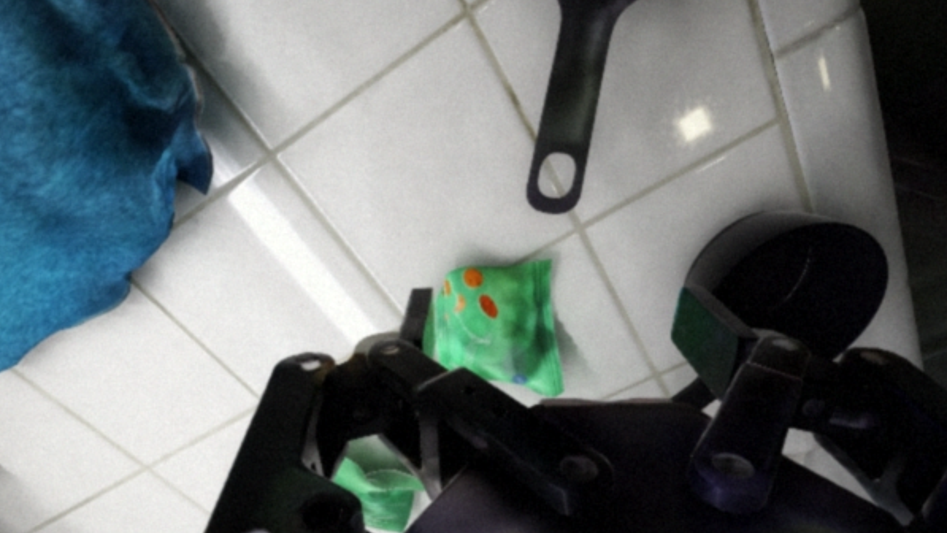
**Along the line the hand is pointing, how far ahead of the fingertips does the green wrapper near (x=473, y=335) lie in cm? No need to be exact.**
6

**State whether the green wrapper near (x=473, y=335) appears left or right of the gripper.**
left

**Do I correct left or right to get aligned with pixel (x=822, y=321)?**
right

**Which way should the end effector shift to line up with pixel (x=24, y=368), left or right?**
left

